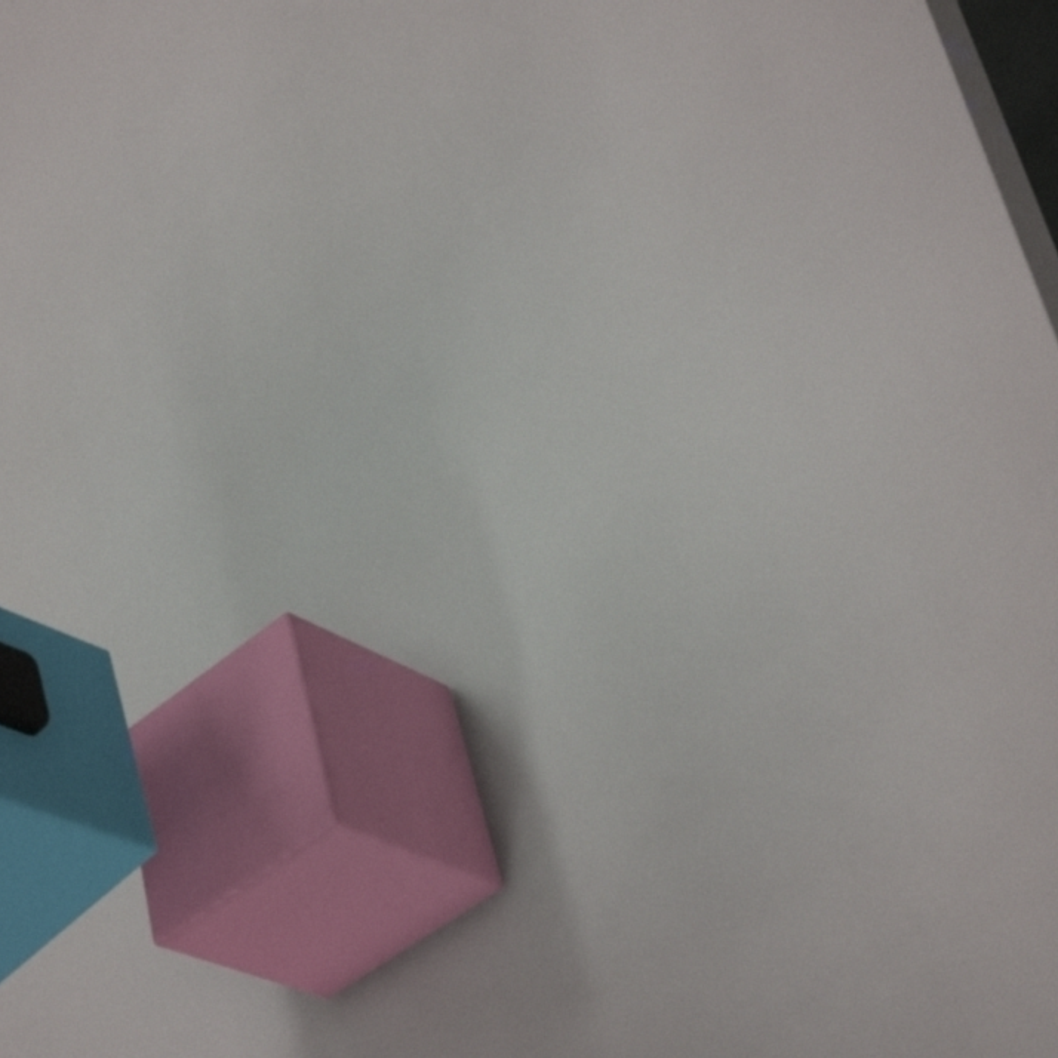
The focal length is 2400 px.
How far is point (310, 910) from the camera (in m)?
0.56
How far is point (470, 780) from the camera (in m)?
0.59
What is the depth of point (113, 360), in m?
0.76
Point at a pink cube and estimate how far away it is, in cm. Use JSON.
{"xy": [271, 817], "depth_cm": 55.0}
